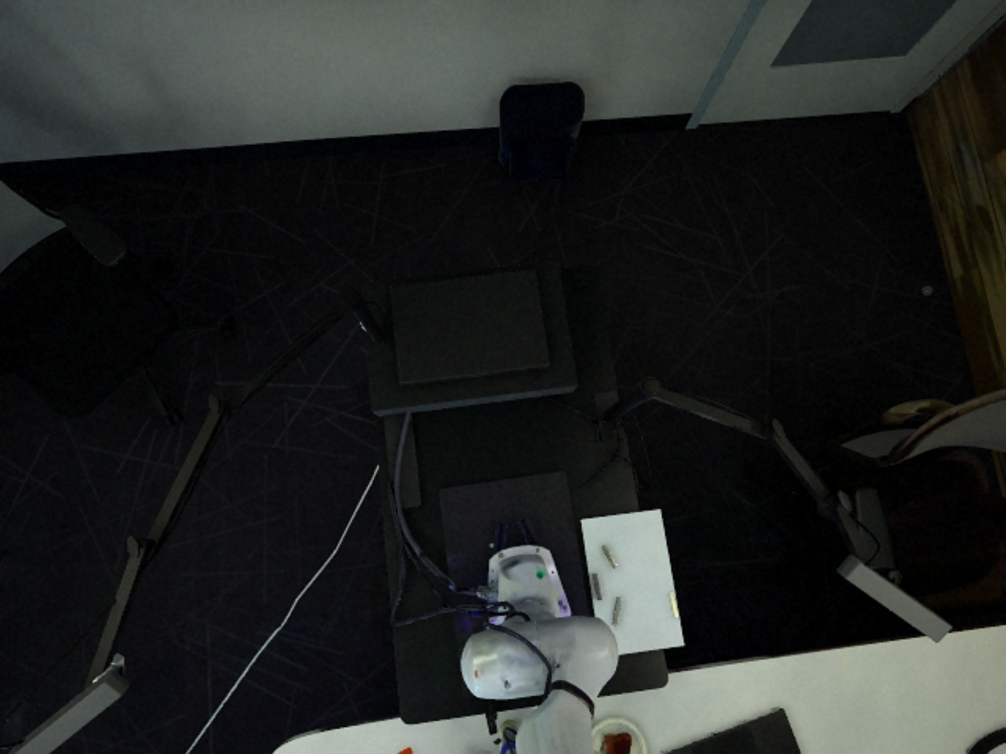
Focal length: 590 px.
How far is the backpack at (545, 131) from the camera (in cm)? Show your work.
True size ≈ 30.4 cm
Edge pixels: (499, 131), (578, 131)
Apparent size = 578 − 499 = 79 px
Depth = focal length × true size / apparent size = 590 × 30.4 / 79 = 227.0 cm
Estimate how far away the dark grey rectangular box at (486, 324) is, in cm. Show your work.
True size ≈ 34.6 cm
Edge pixels: (394, 336), (542, 317)
Apparent size = √((542 − 394)² + (336 − 317)²) = 149 px
Depth = focal length × true size / apparent size = 590 × 34.6 / 149 = 137.0 cm
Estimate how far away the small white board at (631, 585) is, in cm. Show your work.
True size ≈ 30.4 cm
Edge pixels: (621, 514), (642, 651)
Apparent size = √((642 − 621)² + (651 − 514)²) = 139 px
Depth = focal length × true size / apparent size = 590 × 30.4 / 139 = 129.0 cm
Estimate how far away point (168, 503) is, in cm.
100.5
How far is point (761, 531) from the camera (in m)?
2.275
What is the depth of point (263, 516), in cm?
225.1
